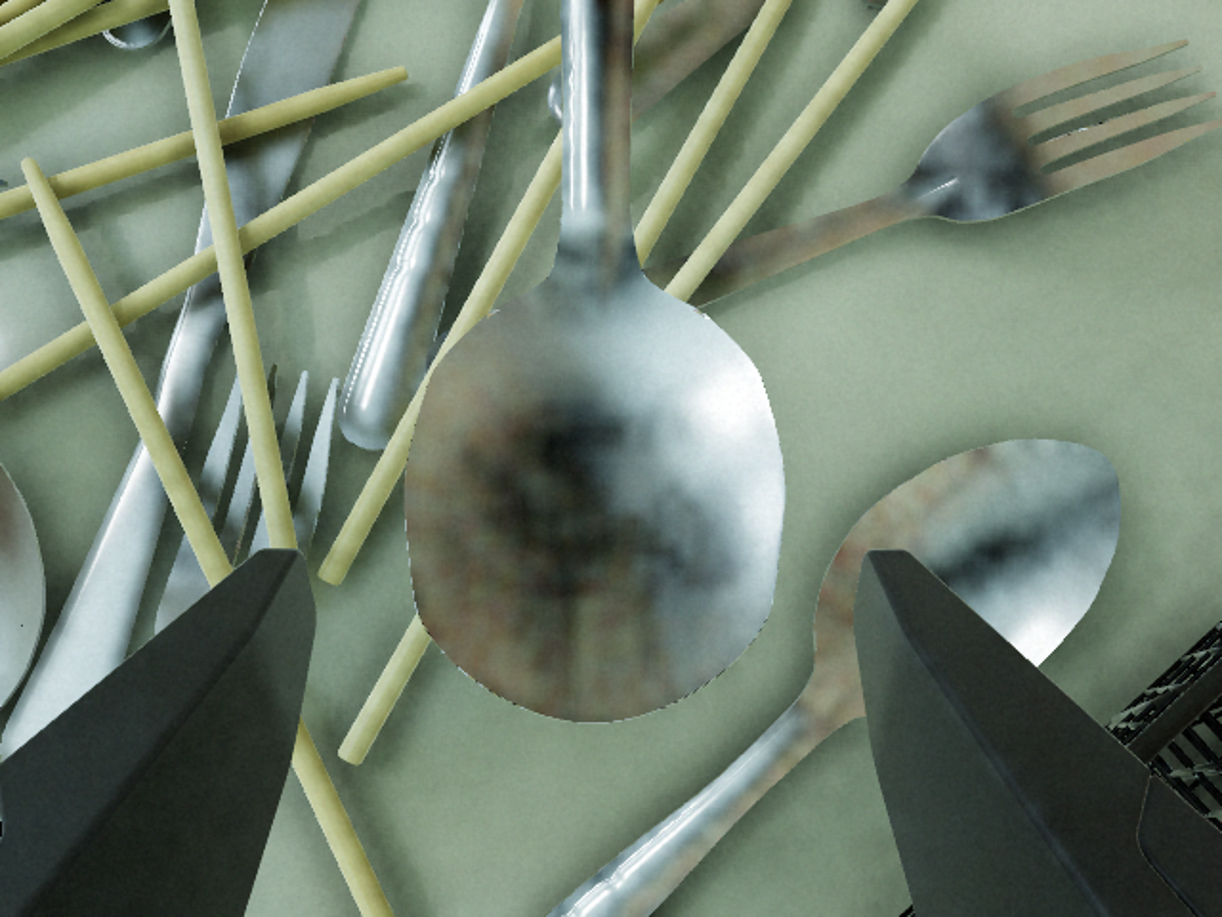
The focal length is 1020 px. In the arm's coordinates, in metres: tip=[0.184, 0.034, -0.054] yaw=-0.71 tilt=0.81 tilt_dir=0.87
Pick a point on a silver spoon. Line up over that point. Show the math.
Silver spoon: at (646, 512)
Where the gripper would land: (586, 592)
Error right in the picture ≈ 0.006 m
Error up in the picture ≈ 0.009 m
Picture right, in the arm's axes = (cos(yaw), sin(yaw)) = (cos(-0.71), sin(-0.71)) = (0.758, -0.652)
Picture up, in the arm's axes = (-sin(yaw), cos(yaw)) = (0.652, 0.758)
Move = error right × picture right + error up × picture up = 0.006 × (0.758, -0.652) + 0.009 × (0.652, 0.758) = (0.010, 0.003) m
Goal = tip + move = (0.184, 0.034) + (0.010, 0.003) = (0.194, 0.037) m
Distance to move = √(0.010² + 0.003²) = 0.010 m
Lined up already (within 0.02 m)? 0.010 < 0.02, so yes
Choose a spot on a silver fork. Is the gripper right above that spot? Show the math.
Silver fork: at (967, 180)
Where the gripper would land: (586, 592)
Error right in the picture ≈ 0.074 m
Error up in the picture ≈ 0.090 m
Picture right, in the arm's axes = (cos(yaw), sin(yaw)) = (cos(-0.71), sin(-0.71)) = (0.758, -0.652)
Picture up, in the arm's axes = (-sin(yaw), cos(yaw)) = (0.652, 0.758)
Move = error right × picture right + error up × picture up = 0.074 × (0.758, -0.652) + 0.090 × (0.652, 0.758) = (0.115, 0.020) m
Goal = tip + move = (0.184, 0.034) + (0.115, 0.020) = (0.299, 0.054) m
Distance to move = √(0.115² + 0.020²) = 0.117 m
Lined up (within 0.02 m)? 0.117 ≥ 0.02, so no
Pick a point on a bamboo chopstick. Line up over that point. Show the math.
Bamboo chopstick: at (67, 256)
Where the gripper would land: (586, 592)
Error right in the picture ≈ -0.107 m
Error up in the picture ≈ 0.071 m
Picture right, in the arm's axes = (cos(yaw), sin(yaw)) = (cos(-0.71), sin(-0.71)) = (0.758, -0.652)
Picture up, in the arm's axes = (-sin(yaw), cos(yaw)) = (0.652, 0.758)
Move = error right × picture right + error up × picture up = -0.107 × (0.758, -0.652) + 0.071 × (0.652, 0.758) = (-0.035, 0.124) m
Goal = tip + move = (0.184, 0.034) + (-0.035, 0.124) = (0.149, 0.158) m
Distance to move = √((-0.035)² + 0.124²) = 0.129 m
Lined up already (within 0.02 m)? 0.129 ≥ 0.02, so no
